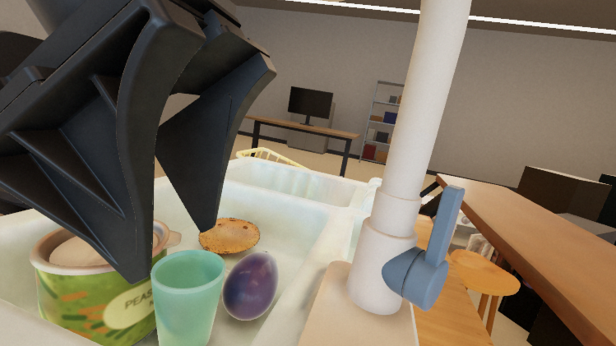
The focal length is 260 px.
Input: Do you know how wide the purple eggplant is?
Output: About 1.5 inches
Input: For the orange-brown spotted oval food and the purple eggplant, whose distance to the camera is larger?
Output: The orange-brown spotted oval food
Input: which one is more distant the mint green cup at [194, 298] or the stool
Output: The stool
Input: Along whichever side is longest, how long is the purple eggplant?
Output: About 2.1 inches
